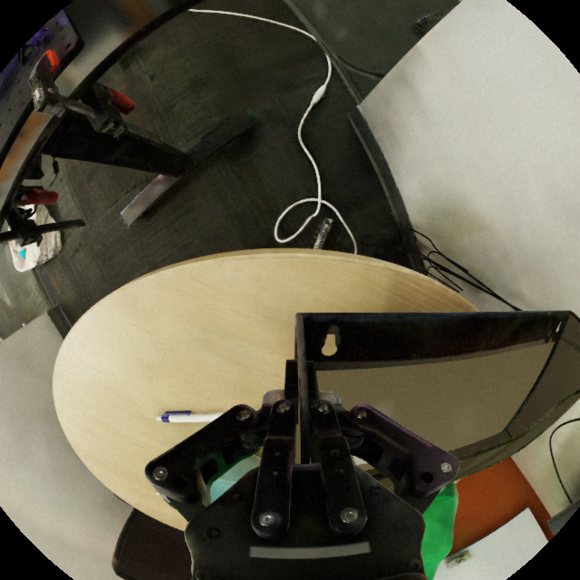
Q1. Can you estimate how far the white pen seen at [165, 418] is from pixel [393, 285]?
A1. approx. 29.2 cm

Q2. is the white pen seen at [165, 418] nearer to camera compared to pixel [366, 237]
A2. yep

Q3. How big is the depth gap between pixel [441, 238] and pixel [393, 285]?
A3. approx. 44.8 cm

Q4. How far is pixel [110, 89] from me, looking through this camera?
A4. approx. 19.3 cm

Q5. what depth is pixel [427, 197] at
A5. approx. 62.6 cm

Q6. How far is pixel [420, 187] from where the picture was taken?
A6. approx. 63.1 cm

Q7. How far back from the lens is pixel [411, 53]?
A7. approx. 31.1 cm

